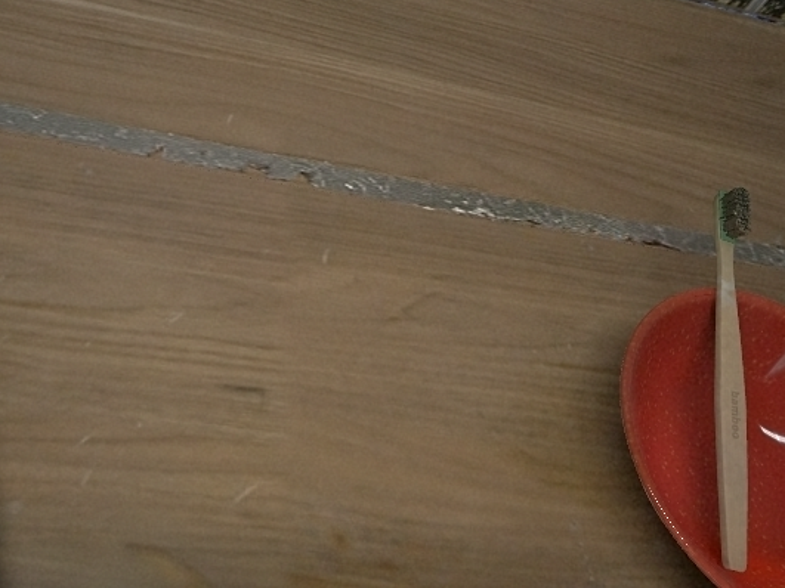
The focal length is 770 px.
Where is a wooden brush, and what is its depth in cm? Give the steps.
Position in the image: (726, 350)
Edge pixels: (732, 189), (735, 571)
Span in the image = sqrt((735 - 732)^2 + (571 - 189)^2) = 382 px
True span: about 18.7 cm
Distance from the camera = focal length * true span / span in the image = 770 * 18.7 / 382 = 37.7 cm
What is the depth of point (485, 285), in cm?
42.9
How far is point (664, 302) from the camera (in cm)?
38.4
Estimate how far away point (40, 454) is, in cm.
32.2
